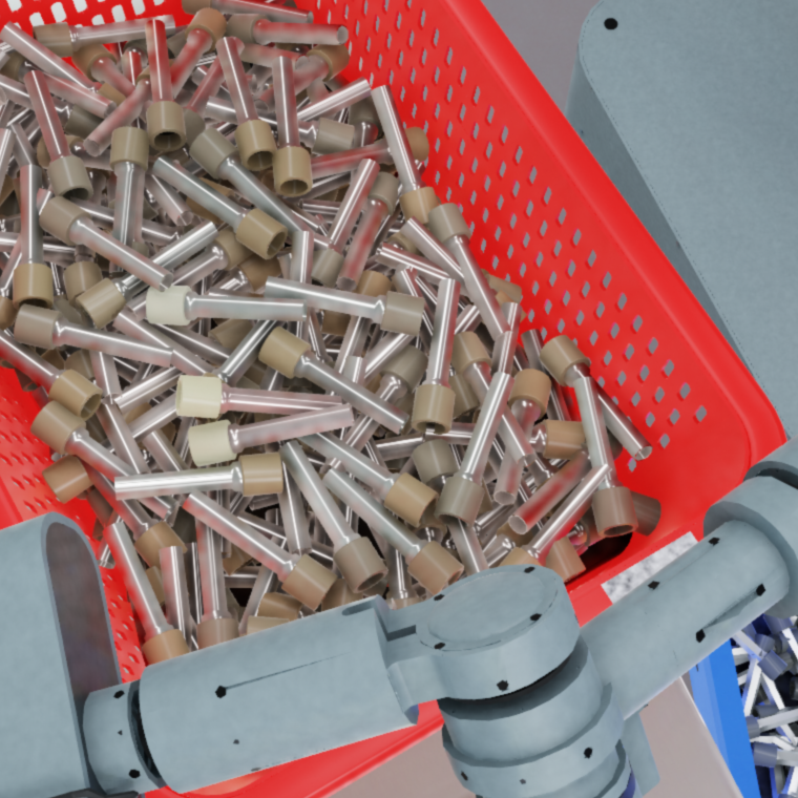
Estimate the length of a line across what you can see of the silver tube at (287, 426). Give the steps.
Actual size ≈ 8.7 cm
Edge pixels: (190, 447), (352, 413)
Size in the image = √((352 - 190)² + (447 - 413)²) = 166 px
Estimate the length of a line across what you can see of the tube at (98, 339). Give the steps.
Actual size ≈ 8.6 cm
Edge pixels: (15, 321), (171, 356)
Size in the image = √((171 - 15)² + (356 - 321)²) = 160 px
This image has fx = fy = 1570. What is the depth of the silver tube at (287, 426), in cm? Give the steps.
Distance from the camera = focal length · actual size / size in the image = 1570 · 8.7 / 166 = 82.3 cm
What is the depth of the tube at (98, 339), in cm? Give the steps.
Distance from the camera = focal length · actual size / size in the image = 1570 · 8.6 / 160 = 84.4 cm
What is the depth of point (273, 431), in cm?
82.4
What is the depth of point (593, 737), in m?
0.479
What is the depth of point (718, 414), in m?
0.770
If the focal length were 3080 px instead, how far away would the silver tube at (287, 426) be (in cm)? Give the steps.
Distance from the camera = focal length · actual size / size in the image = 3080 · 8.7 / 166 = 161.4 cm
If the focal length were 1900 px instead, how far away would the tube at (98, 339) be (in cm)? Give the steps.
Distance from the camera = focal length · actual size / size in the image = 1900 · 8.6 / 160 = 102.1 cm
